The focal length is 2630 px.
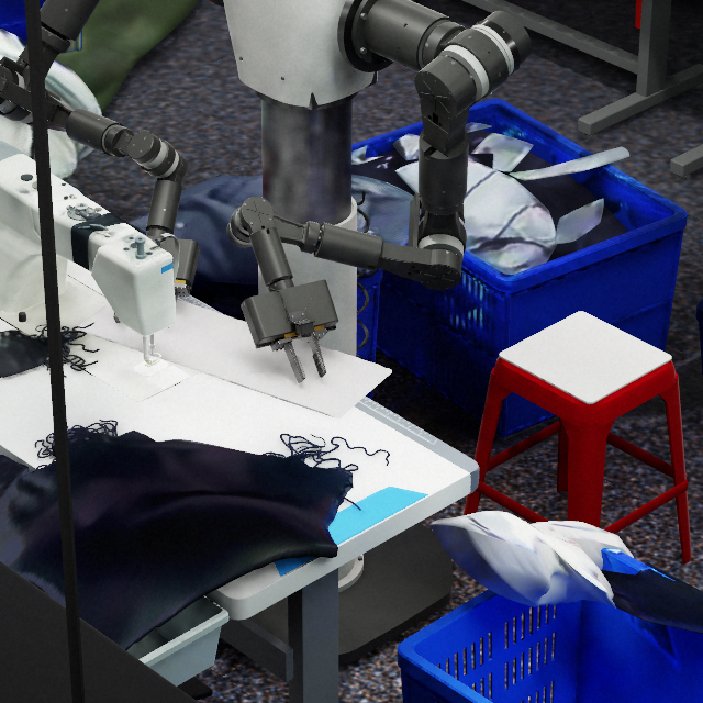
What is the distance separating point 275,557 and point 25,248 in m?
0.868

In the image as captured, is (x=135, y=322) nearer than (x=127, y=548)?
No

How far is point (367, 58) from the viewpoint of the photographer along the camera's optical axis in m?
4.354

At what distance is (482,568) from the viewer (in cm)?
420.6

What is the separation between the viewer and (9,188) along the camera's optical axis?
4414mm

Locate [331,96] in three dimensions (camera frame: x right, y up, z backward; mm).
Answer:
(-34, 434, -4462)

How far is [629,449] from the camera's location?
5.210 metres

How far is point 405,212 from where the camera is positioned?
18.009ft

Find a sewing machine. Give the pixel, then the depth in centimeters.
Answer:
(148, 297), 424.0 centimeters

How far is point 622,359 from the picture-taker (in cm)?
496.0

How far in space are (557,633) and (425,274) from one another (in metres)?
0.661

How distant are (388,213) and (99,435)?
1.426 m

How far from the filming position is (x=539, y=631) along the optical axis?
4.486 m

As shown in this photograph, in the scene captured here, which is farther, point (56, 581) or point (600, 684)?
point (600, 684)

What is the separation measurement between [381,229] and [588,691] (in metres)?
1.201

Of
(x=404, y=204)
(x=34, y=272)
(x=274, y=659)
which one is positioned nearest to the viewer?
(x=274, y=659)

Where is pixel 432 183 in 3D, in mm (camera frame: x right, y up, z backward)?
(133, 276, -4334)

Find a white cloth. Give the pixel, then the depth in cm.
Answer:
(529, 565), 418.2 cm

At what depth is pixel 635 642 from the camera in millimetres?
4481
